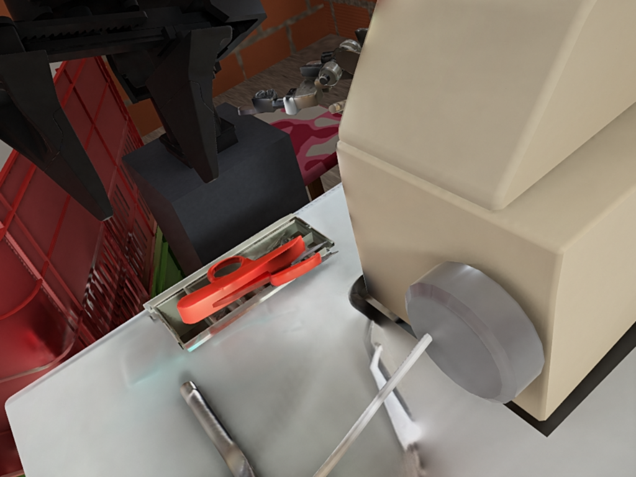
> what is distance between the metal sewing machine mechanism located at column 326, row 68 and the machine hand wheel located at column 468, row 303
(a) 10 centimetres
(b) 18 centimetres
b
> How much further away from here is the metal sewing machine mechanism located at column 326, row 68 than the machine hand wheel located at column 468, row 303?
(a) 12 centimetres
(b) 23 centimetres
(c) 90 centimetres
(d) 46 centimetres
a
> What distance is the red thread snips located at column 237, row 288 from the camera at?
(a) 82 centimetres
(b) 38 centimetres
(c) 18 centimetres
(d) 8 centimetres
b
